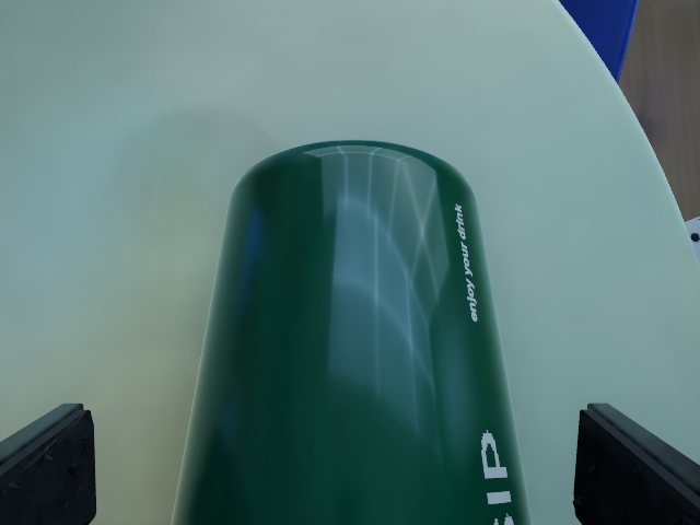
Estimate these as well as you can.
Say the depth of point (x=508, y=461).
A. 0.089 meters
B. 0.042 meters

A

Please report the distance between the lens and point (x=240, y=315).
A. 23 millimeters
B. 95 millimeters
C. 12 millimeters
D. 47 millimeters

B

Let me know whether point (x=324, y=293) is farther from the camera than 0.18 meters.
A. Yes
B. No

B

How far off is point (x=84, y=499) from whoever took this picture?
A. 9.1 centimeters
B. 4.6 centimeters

A

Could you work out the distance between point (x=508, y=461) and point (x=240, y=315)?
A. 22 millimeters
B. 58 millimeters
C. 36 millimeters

B

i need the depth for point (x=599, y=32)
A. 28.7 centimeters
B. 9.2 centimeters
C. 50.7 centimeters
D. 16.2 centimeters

A

